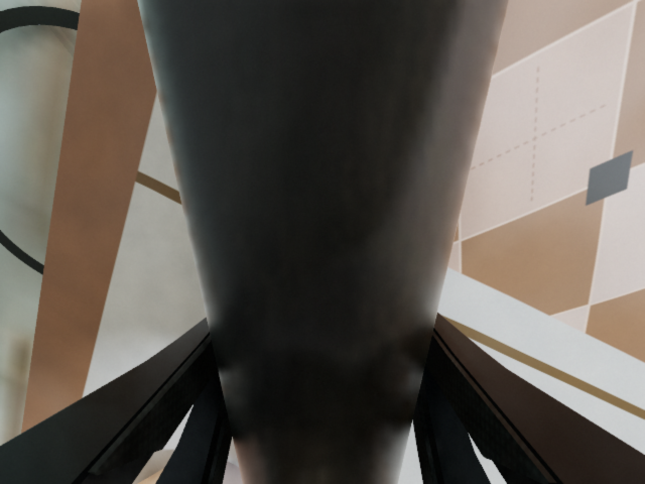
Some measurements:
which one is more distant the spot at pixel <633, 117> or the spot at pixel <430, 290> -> spot at pixel <633, 117>
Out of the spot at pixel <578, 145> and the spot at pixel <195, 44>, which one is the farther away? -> spot at pixel <578, 145>
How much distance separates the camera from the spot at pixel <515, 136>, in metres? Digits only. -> 0.119
